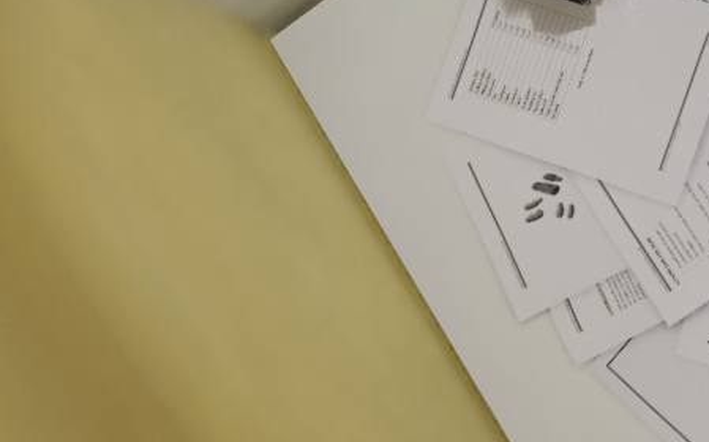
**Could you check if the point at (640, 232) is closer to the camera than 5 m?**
Yep.

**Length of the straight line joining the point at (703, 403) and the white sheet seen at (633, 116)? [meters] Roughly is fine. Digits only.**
0.3

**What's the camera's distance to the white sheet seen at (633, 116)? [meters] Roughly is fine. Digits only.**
2.1

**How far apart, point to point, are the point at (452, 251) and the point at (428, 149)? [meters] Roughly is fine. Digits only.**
0.1

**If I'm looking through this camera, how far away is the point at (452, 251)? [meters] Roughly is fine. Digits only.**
2.2

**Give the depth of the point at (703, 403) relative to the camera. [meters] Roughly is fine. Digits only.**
2.1

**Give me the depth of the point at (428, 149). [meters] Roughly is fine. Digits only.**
2.2

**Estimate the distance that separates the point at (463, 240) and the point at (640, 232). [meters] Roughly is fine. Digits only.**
0.2

